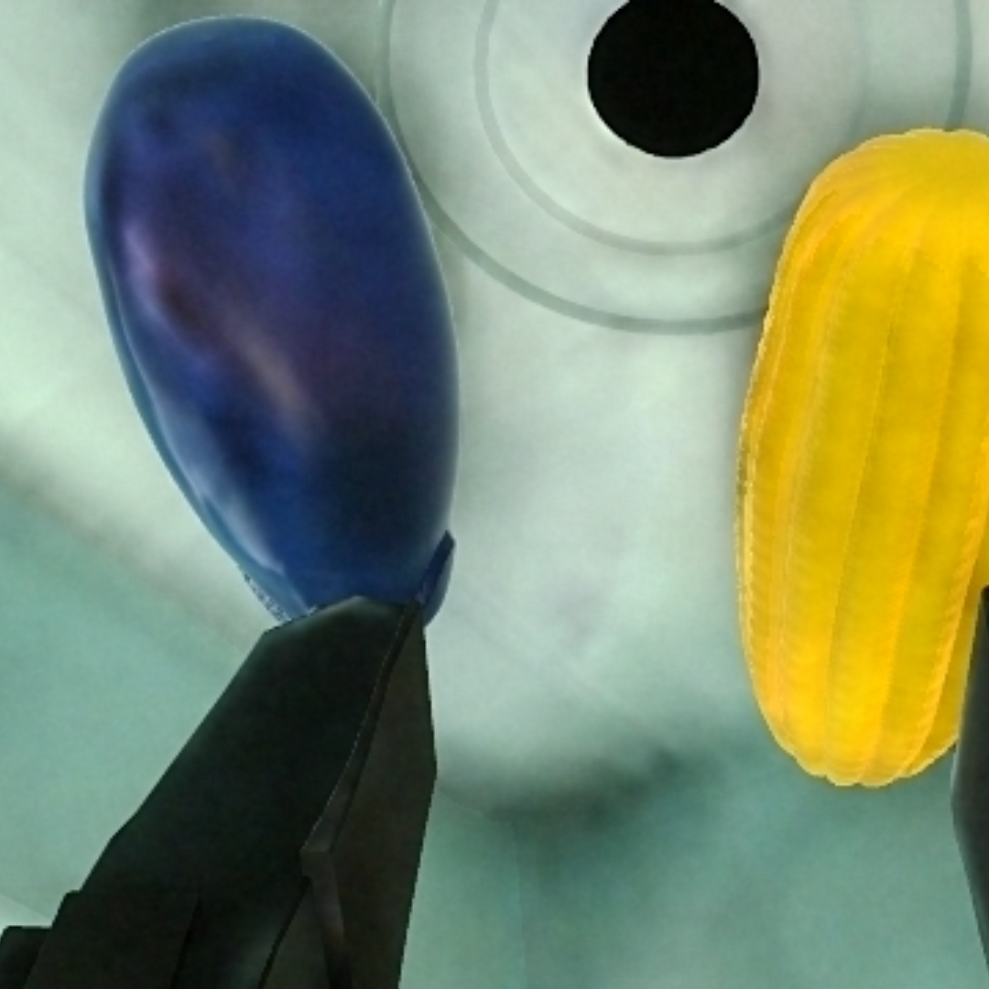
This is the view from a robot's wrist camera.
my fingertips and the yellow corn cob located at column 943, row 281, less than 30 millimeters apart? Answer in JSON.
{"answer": false}
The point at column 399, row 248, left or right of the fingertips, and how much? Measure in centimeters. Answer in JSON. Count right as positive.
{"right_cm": -2.7}
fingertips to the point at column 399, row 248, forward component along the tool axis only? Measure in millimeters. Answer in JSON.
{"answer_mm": 19}
